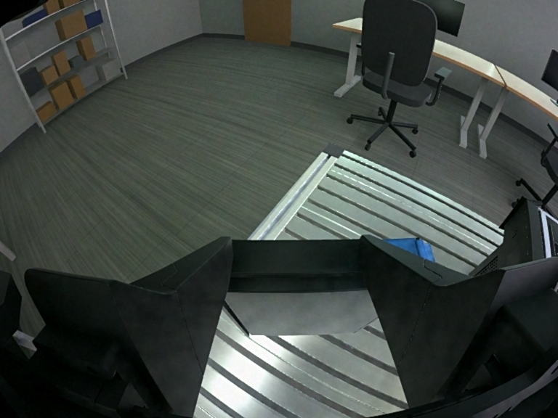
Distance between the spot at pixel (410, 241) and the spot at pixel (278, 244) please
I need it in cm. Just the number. 6
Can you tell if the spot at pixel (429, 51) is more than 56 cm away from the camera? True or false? True.
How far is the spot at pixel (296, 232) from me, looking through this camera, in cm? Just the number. 44
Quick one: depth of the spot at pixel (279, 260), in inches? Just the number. 5
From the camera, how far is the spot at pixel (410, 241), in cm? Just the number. 11
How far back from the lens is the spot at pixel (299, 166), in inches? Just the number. 67
